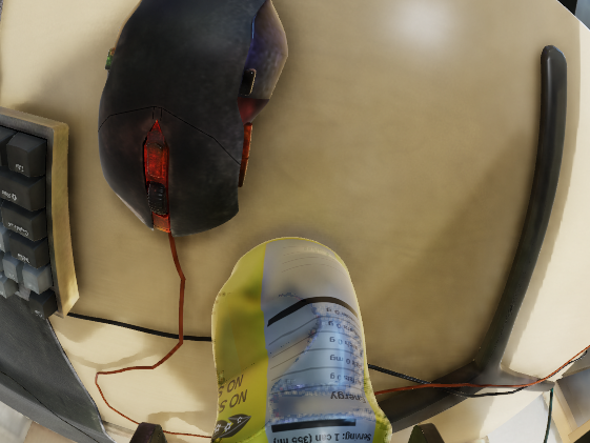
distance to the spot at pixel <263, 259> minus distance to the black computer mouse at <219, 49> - 2.1 inches
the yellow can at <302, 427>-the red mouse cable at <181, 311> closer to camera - the yellow can
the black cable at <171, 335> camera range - 7.6 inches
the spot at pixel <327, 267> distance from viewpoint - 4.5 inches
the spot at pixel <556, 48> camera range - 3.7 inches
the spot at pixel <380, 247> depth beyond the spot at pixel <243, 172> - 1.8 inches
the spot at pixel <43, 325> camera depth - 7.9 inches
